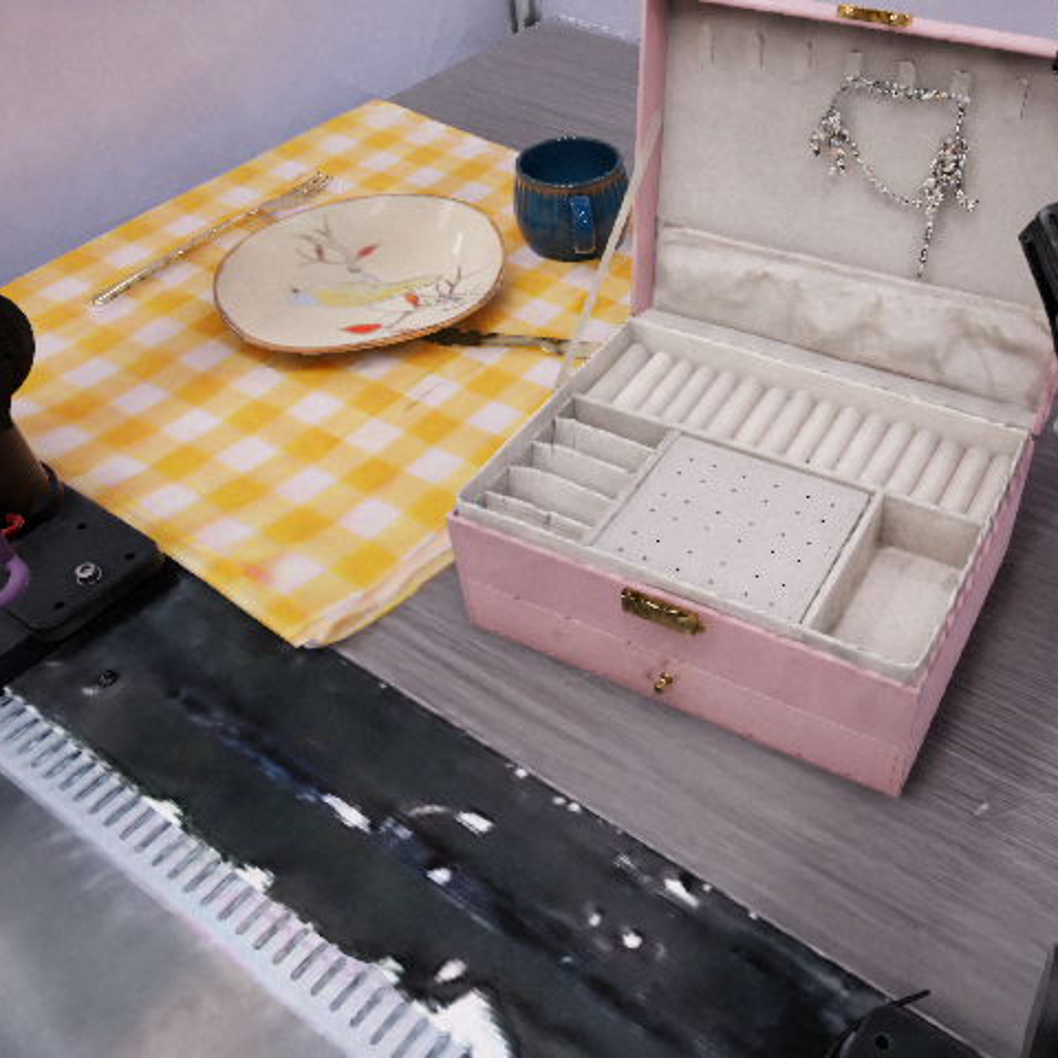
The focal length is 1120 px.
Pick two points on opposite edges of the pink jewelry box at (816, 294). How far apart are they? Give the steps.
True size: about 33.1 cm
Edges: (661, 702), (922, 17)
Size in the image = sqrt((922 - 661)^2 + (702 - 17)^2) = 733 px
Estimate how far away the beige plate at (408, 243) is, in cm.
74.0
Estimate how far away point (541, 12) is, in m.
1.20
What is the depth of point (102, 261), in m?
0.82
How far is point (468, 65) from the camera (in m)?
1.07
